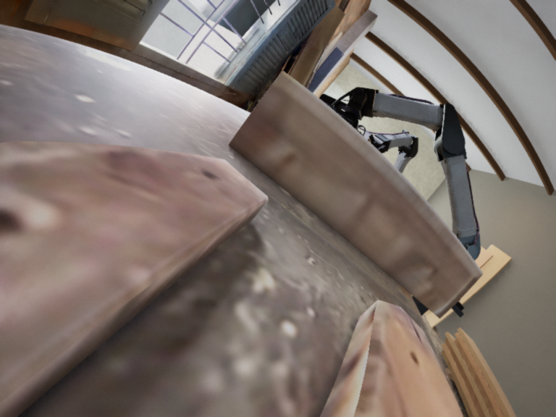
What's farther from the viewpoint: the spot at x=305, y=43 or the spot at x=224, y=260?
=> the spot at x=305, y=43
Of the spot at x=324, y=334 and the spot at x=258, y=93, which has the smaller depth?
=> the spot at x=324, y=334
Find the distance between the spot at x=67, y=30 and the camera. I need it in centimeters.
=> around 38.9 centimetres
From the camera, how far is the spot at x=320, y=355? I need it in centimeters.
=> around 7.9 centimetres
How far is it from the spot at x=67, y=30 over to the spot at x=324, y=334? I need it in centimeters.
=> around 85.5 centimetres
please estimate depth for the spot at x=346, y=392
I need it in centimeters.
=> around 5.6 centimetres
